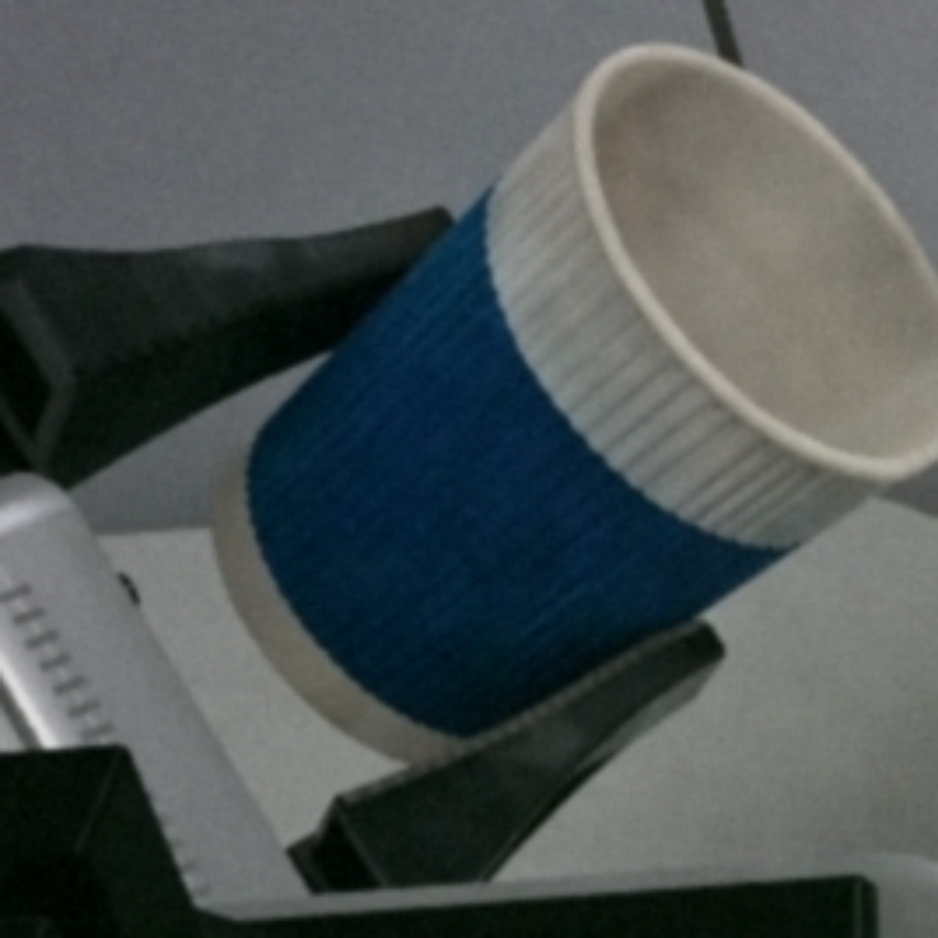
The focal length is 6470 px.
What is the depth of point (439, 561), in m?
0.90
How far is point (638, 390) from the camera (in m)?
0.87
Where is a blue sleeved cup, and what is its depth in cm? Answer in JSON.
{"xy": [474, 421], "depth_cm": 88.8}
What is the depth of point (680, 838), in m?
1.27
